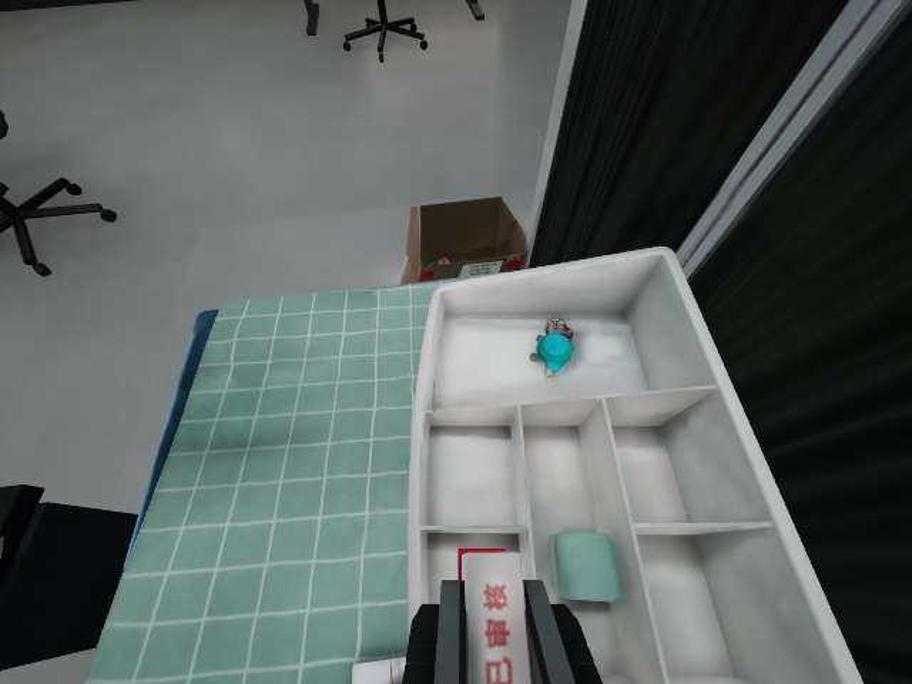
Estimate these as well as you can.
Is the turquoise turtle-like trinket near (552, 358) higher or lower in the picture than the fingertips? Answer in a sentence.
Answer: In the picture, the turquoise turtle-like trinket near (552, 358) appears higher than the fingertips.
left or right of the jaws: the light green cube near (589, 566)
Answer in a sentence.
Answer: Relative to the end effector, the light green cube near (589, 566) falls on the right.
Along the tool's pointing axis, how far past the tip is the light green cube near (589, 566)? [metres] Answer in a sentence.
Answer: The forward offset of the light green cube near (589, 566) from the gripper's fingertips along the gripper's axis is 0.059 metres.
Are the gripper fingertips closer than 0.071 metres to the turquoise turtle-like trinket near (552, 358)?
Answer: nope
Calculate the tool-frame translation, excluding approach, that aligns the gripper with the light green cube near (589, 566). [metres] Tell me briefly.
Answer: The gripper should go 0.049 metres right and 0.033 metres down.
